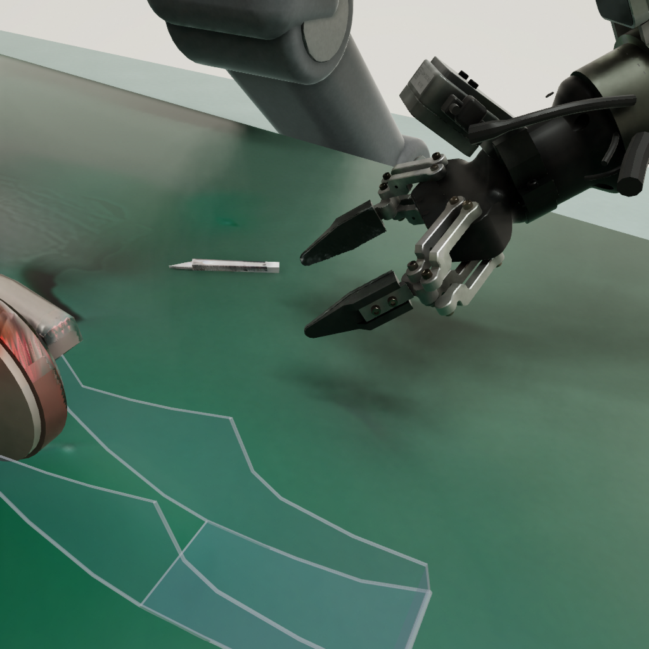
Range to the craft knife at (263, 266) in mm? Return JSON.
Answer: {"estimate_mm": 500}
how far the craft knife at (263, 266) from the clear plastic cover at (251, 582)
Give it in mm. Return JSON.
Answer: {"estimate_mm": 276}
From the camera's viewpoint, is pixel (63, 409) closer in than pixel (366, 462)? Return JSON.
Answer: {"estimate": true}
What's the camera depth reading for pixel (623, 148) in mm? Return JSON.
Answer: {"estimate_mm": 322}
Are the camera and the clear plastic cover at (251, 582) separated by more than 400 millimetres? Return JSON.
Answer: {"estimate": false}
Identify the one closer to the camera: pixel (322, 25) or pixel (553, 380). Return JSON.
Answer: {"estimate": "pixel (553, 380)"}
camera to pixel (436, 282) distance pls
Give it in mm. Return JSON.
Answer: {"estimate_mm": 313}
